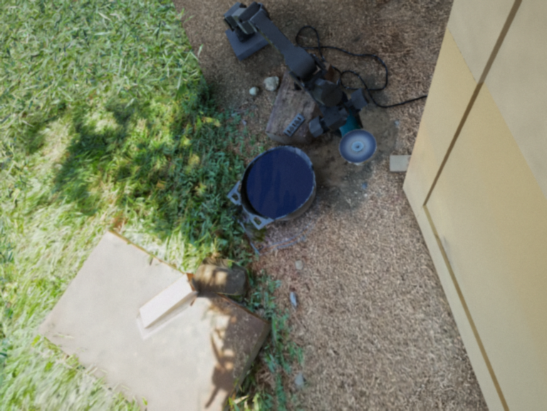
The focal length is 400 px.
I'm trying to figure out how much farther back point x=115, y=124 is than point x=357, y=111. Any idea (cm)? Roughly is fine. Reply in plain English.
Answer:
Relative to point x=357, y=111, point x=115, y=124 is further back by 41 cm.
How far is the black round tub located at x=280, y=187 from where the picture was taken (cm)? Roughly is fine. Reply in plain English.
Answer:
From the viewpoint of this photo, the black round tub located at x=280, y=187 is 122 cm away.
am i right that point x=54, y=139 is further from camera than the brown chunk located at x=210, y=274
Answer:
Yes
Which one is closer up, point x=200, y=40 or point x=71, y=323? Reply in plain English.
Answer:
Checking point x=200, y=40 against point x=71, y=323, the one with less depth is point x=71, y=323.
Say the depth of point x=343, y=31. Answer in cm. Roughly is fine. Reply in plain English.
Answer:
The picture puts point x=343, y=31 at a depth of 137 cm.
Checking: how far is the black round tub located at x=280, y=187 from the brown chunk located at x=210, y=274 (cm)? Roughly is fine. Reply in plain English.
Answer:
The direct distance between the black round tub located at x=280, y=187 and the brown chunk located at x=210, y=274 works out to 34 cm.
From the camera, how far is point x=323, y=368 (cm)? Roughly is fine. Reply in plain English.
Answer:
Point x=323, y=368 lies at roughly 108 cm from the camera.
